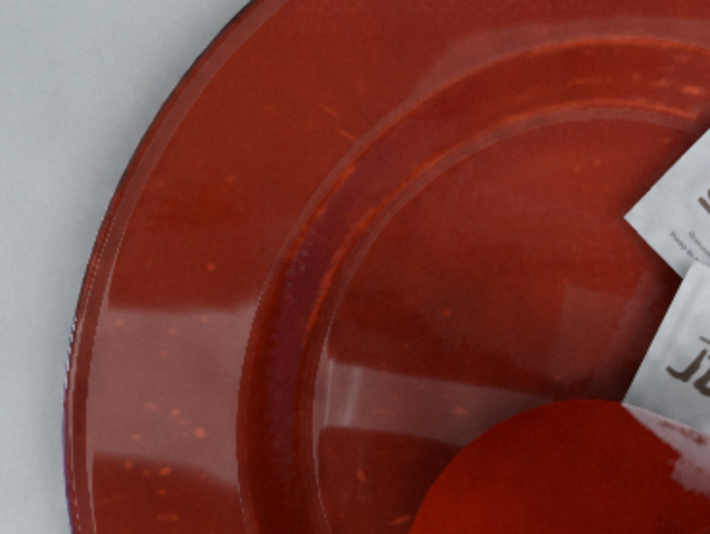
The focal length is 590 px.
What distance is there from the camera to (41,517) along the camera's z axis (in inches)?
5.73

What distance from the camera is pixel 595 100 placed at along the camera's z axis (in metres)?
0.151

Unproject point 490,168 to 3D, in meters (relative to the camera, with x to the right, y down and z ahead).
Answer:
(0.035, -0.024, 0.151)

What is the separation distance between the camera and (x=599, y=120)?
0.500ft

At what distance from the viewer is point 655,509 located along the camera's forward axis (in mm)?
62

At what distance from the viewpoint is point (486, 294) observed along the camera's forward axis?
148 mm

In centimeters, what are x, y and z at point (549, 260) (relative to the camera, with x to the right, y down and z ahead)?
(5.1, -0.1, 14.9)

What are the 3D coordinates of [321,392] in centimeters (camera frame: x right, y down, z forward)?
(-0.7, 3.2, 14.6)

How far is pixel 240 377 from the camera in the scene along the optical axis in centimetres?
13.4

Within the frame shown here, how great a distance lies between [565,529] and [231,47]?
0.111 metres

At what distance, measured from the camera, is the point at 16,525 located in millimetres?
145

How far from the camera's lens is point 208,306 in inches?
5.23

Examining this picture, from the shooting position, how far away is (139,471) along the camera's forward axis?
128 millimetres
